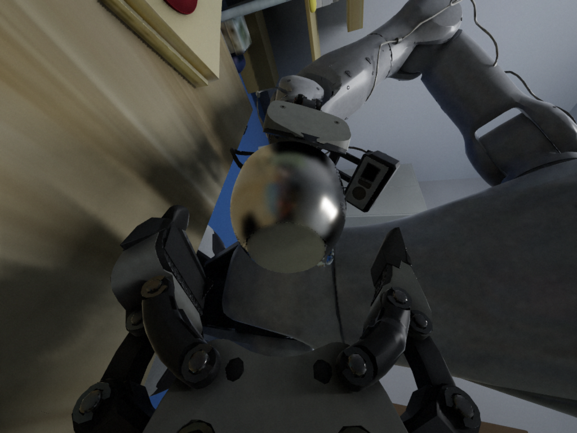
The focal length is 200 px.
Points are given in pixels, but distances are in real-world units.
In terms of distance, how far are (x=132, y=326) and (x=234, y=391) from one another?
1.90 inches

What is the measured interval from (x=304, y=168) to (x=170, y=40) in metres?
0.249

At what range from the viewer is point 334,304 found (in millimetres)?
267

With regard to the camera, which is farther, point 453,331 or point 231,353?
point 453,331

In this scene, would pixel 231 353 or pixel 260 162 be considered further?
pixel 260 162

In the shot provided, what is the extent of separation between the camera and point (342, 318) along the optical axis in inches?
10.30

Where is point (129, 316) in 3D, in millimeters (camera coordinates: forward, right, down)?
(77, -62, 39)

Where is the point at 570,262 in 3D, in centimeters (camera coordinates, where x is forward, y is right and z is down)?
(18.5, 26.3, 4.3)

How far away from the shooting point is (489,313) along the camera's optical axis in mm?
204

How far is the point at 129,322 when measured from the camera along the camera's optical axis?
0.247 feet

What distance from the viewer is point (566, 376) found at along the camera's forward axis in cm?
17.1

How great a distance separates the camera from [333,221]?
0.108 m

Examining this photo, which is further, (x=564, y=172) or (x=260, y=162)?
(x=564, y=172)

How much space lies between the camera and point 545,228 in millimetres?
205

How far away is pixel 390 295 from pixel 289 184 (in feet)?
0.216

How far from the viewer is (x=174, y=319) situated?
63 millimetres

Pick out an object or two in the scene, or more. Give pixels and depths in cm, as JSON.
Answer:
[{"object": "shiny metal container", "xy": [306, 199], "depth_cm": 10.0}, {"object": "cream book", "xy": [176, 28], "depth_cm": 21.3}]

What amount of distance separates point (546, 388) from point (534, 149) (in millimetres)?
337
